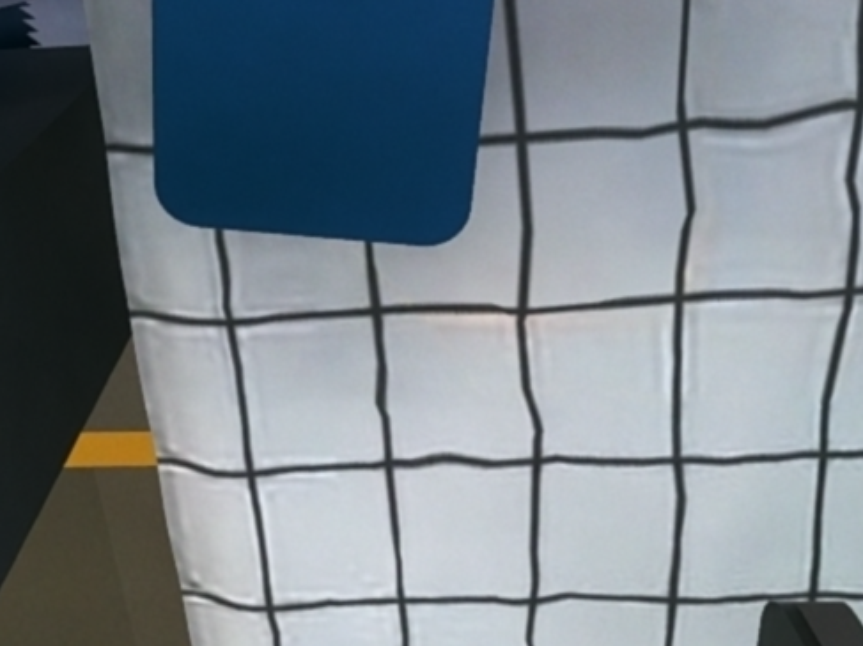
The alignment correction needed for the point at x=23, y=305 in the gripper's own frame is 13 centimeters left and 10 centimeters down.
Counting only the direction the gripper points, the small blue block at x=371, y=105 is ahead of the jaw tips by 9 centimeters.
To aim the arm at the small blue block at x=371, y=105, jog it 1 centimeter to the right and 4 centimeters up.
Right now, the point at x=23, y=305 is 34 centimeters from the gripper tips.
